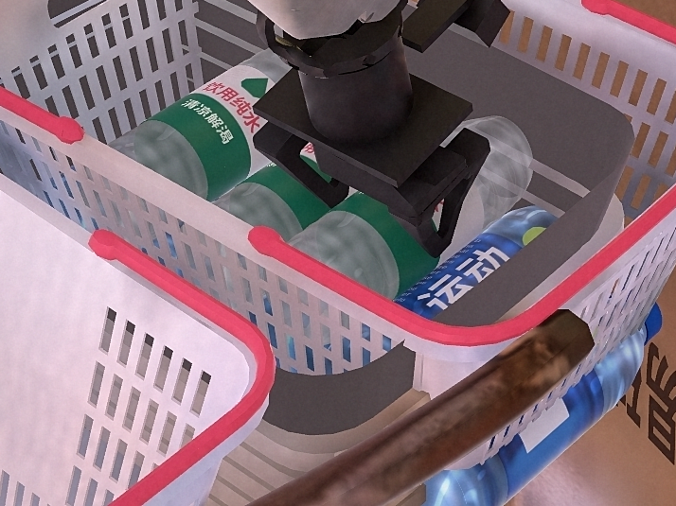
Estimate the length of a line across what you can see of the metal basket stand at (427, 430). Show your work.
True size ~ 3.2 cm
Edges: (414, 410), (449, 466)
Size in the image = sqrt((449 - 414)**2 + (466 - 410)**2) = 66 px
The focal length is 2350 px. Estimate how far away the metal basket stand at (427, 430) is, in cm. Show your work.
Depth = focal length * true size / size in the image = 2350 * 3.2 / 66 = 113.9 cm
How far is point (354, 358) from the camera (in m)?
1.258
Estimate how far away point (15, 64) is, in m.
1.438
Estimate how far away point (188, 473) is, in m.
1.079
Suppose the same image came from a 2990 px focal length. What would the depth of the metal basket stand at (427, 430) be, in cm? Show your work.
Depth = focal length * true size / size in the image = 2990 * 3.2 / 66 = 145.0 cm
